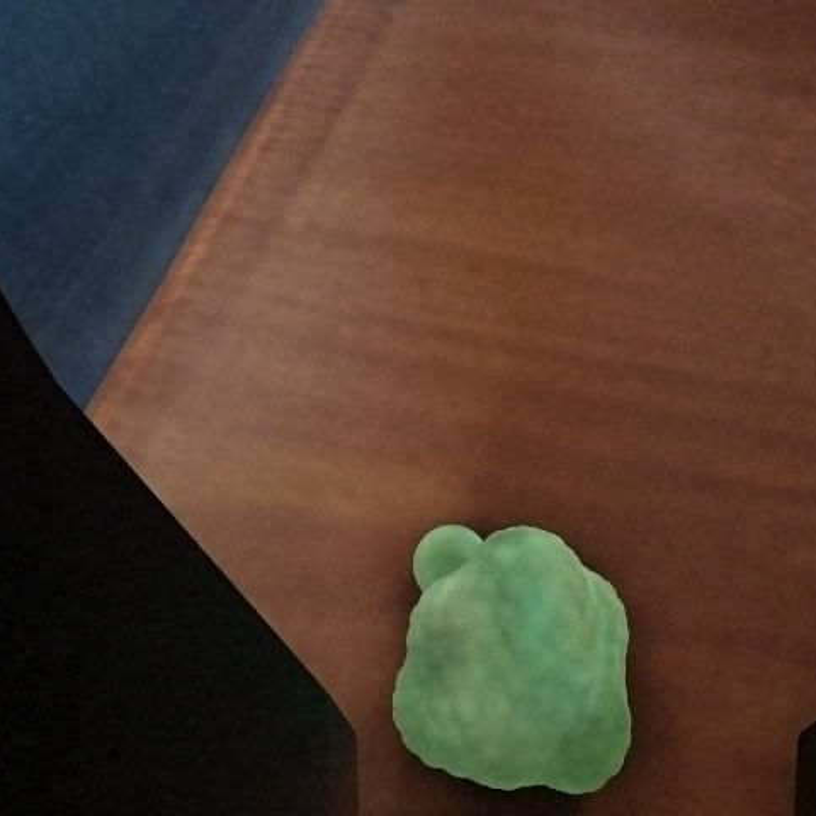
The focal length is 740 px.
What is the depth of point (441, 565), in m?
0.11
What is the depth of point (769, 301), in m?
0.16
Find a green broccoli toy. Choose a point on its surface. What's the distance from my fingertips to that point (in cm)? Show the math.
Where the fingertips would meet: at (576, 773), depth ≈ 8.9 cm
Green broccoli toy: at (492, 692), depth ≈ 8.7 cm
Ahead = object depth - fingertip depth = 8.7 - 8.9 = -0.2 cm
Right of the fingertips ≈ -1.0 cm
Down from the fingertips ≈ -1.0 cm
Distance = √(ahead² + right² + down²) = √((-0.2)² + (-1.0)² + (-1.0)²) = 1.4 cm
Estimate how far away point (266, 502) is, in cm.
12.8
